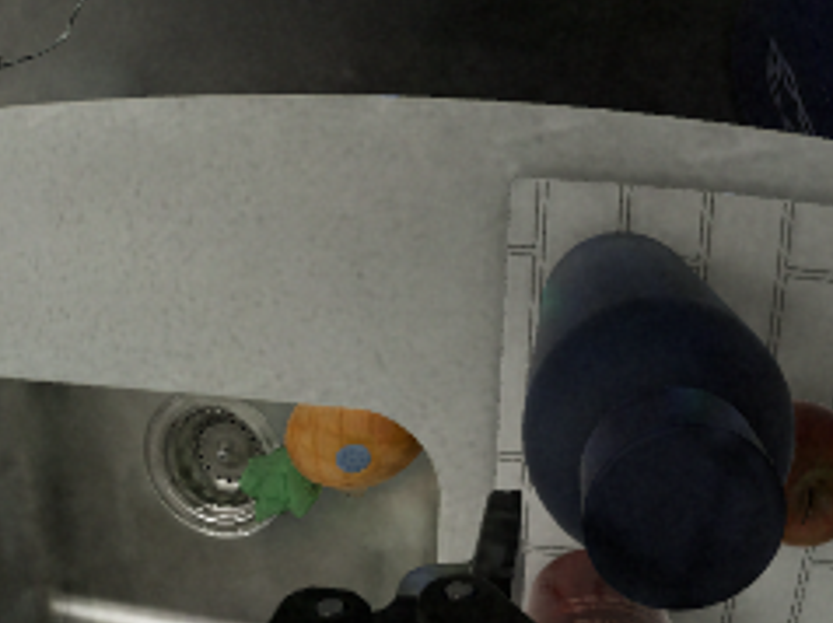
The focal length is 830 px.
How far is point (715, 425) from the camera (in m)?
0.157
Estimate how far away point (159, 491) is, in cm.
59.4
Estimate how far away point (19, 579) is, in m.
0.608
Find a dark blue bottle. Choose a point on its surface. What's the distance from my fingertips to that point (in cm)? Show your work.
Where the fingertips would meet: pixel (699, 517), depth ≈ 17.1 cm
Dark blue bottle: pixel (624, 341), depth ≈ 18.9 cm
Forward = object depth - fingertip depth = 18.9 - 17.1 = 1.8 cm
Right of the fingertips ≈ -1.4 cm
Down from the fingertips ≈ -3.9 cm
Distance = sqrt(forward^2 + right^2 + down^2) = sqrt(1.8^2 + (-1.4)^2 + (-3.9)^2) = 4.5 cm
